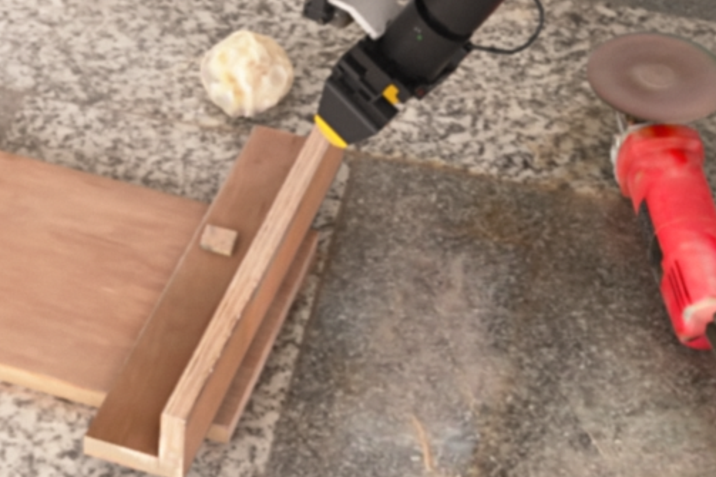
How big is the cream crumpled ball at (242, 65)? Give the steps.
Real size ~ 7.8 cm
Edge pixels: (227, 37), (266, 108)
Size in pixels = sqrt((266 - 227)**2 + (108 - 37)**2) = 81 px
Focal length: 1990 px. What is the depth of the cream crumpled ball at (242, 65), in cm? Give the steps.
Distance = focal length * real size / size in pixels = 1990 * 7.8 / 81 = 191.6 cm
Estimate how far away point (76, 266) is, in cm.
172.2
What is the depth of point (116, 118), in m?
1.915
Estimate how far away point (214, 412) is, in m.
1.581
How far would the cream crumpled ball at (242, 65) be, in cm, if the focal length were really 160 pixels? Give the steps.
Distance = focal length * real size / size in pixels = 160 * 7.8 / 81 = 15.4 cm
